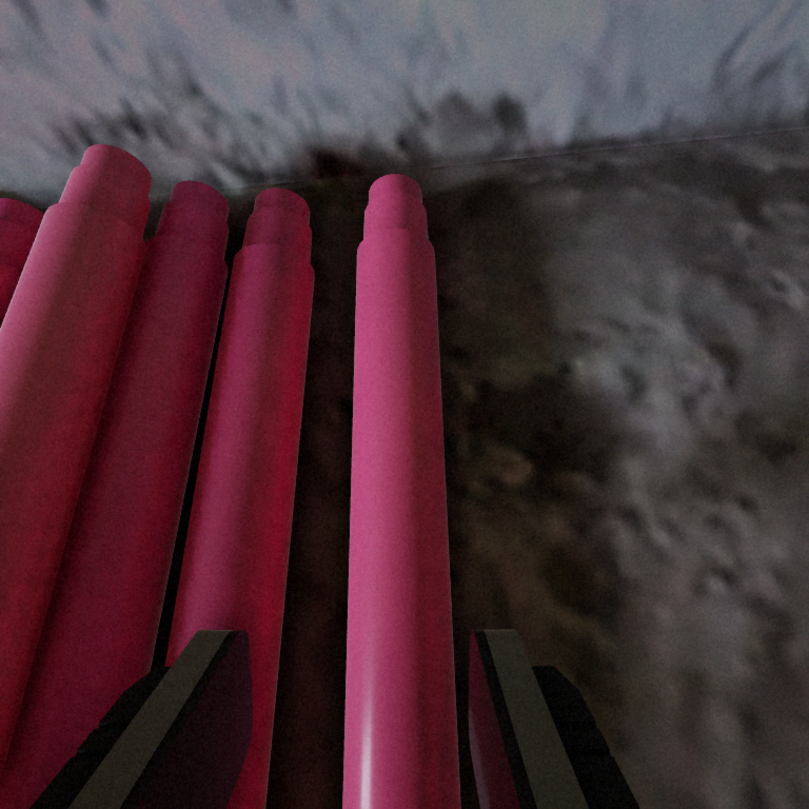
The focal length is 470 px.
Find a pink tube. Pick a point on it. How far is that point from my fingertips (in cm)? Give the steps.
Where the fingertips would meet: at (356, 707), depth ≈ 7.2 cm
Pink tube: at (377, 756), depth ≈ 9.2 cm
Ahead = object depth - fingertip depth = 9.2 - 7.2 = 2.0 cm
Right of the fingertips ≈ 0.2 cm
Down from the fingertips ≈ 2.3 cm
Distance = √(ahead² + right² + down²) = √(2.0² + 0.2² + 2.3²) = 3.1 cm
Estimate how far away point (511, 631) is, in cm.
7.3
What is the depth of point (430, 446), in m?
0.117
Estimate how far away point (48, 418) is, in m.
0.105
